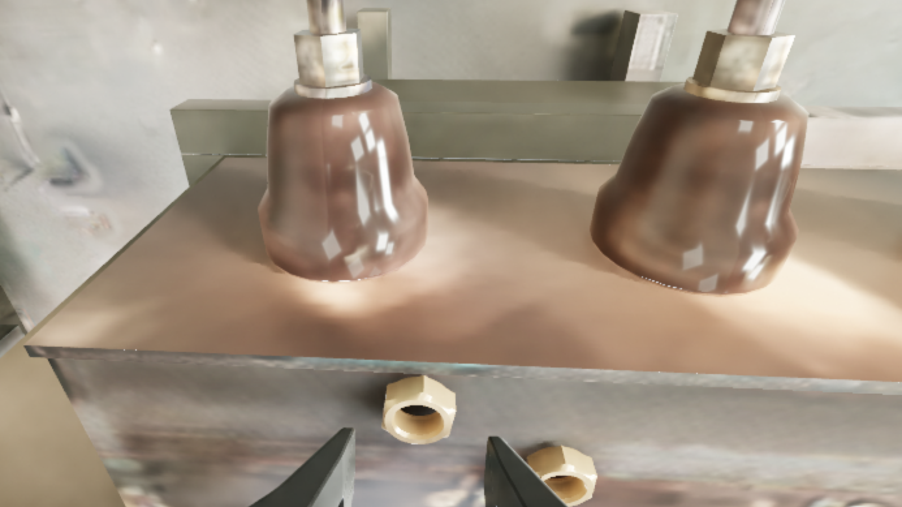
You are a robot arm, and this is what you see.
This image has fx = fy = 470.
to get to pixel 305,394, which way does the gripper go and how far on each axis To get to pixel 305,394: 1.2in left, 0.3in up and 0.5in forward.
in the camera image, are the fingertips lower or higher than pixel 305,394 In the camera image, the fingertips appear lower than pixel 305,394.
